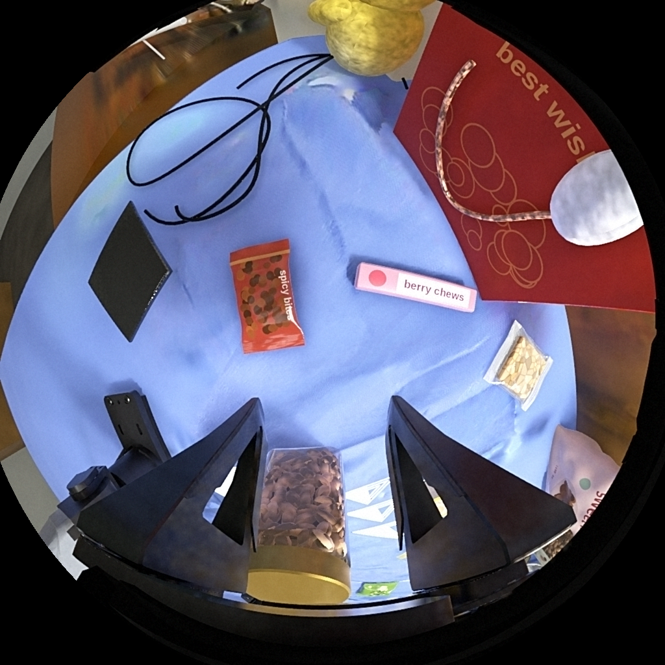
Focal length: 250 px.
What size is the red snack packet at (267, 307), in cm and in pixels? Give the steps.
True span ≈ 9.2 cm
Edges: (258, 244), (274, 349)
Span in pixels = √((274 - 258)² + (349 - 244)²) = 106 px
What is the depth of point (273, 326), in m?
0.200
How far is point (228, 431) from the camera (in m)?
0.068
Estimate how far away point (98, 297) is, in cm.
19.7
